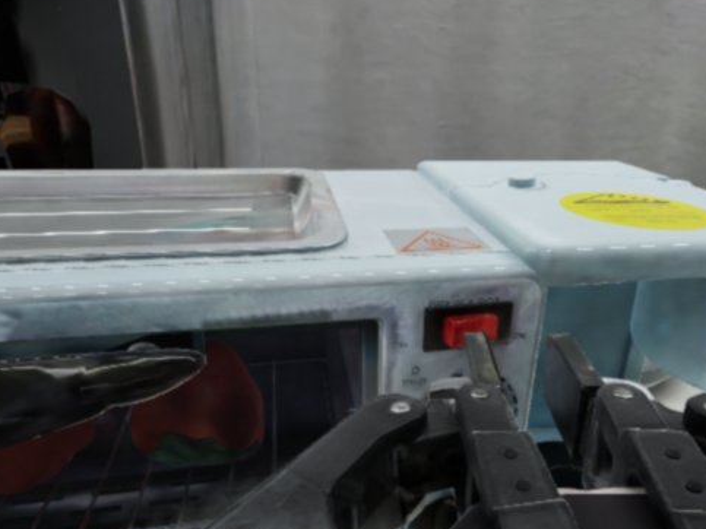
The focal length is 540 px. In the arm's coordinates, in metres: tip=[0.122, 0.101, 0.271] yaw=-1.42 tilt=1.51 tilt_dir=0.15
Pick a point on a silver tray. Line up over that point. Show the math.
Silver tray: pixel (198, 214)
Going straight down, the gripper lands: below the image
Error right in the image: about -0.134 m
Error up in the image: about 0.109 m
Image right, in the arm's axes = (cos(yaw), sin(yaw)) = (cos(-1.42), sin(-1.42)) = (0.150, -0.989)
Image up, in the arm's axes = (-sin(yaw), cos(yaw)) = (0.989, 0.150)
Move = error right * image right + error up * image up = -0.134 * (0.150, -0.989) + 0.109 * (0.989, 0.150) = (0.088, 0.149) m
Target = tip + move = (0.122, 0.101) + (0.088, 0.149) = (0.210, 0.250) m
Length of the move = sqrt(0.088^2 + 0.149^2) = 0.173 m
Lined up already (within 0.02 m)? 0.173 >= 0.02, so no
